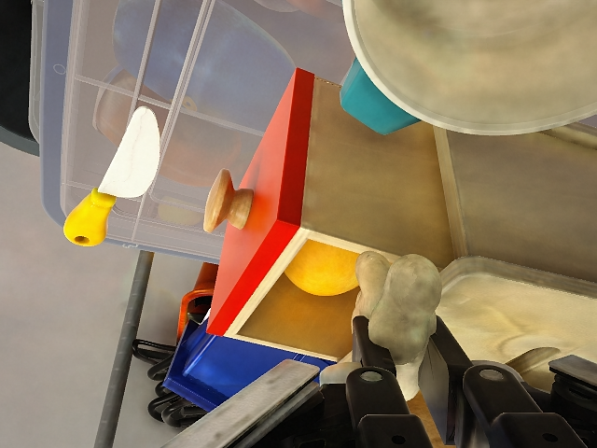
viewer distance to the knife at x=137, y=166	30.6 centimetres.
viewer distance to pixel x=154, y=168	30.8 centimetres.
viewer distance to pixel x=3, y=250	90.3 centimetres.
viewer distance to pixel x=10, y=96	40.3 centimetres.
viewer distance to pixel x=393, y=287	13.9 centimetres.
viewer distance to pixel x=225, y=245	30.1 centimetres.
